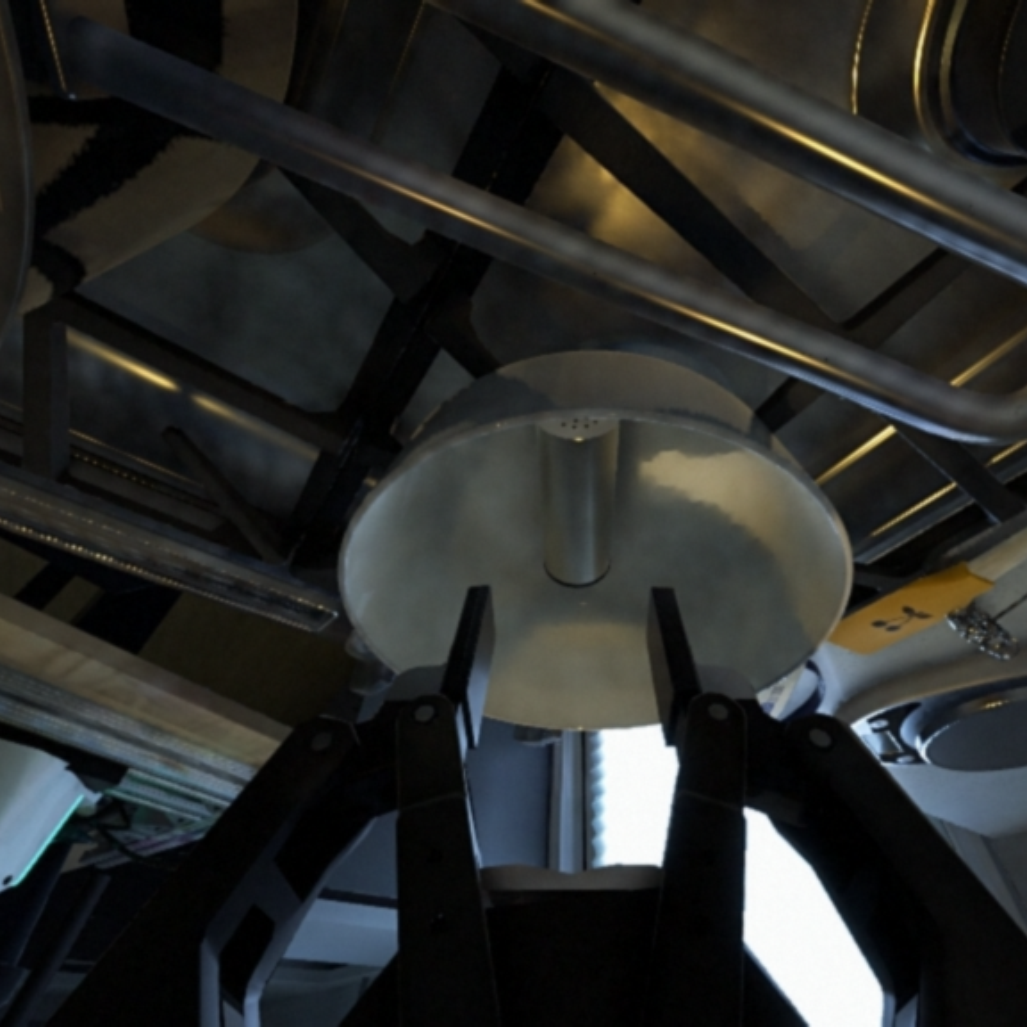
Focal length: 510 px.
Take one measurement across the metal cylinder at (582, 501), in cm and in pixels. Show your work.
Real size: about 2.9 cm
Opposite edges: (540, 499), (613, 504)
Apparent size = sqrt((613 - 540)^2 + (504 - 499)^2) = 73 px
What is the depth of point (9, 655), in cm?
45.2
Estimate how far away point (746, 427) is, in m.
0.14
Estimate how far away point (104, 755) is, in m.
0.50
